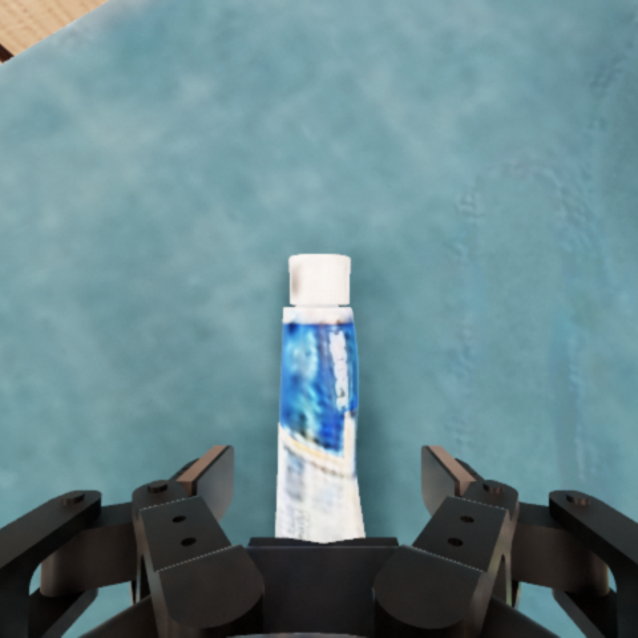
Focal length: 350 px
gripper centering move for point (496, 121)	right 92 mm, up 171 mm
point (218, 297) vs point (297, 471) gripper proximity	point (297, 471)
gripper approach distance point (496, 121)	44 mm
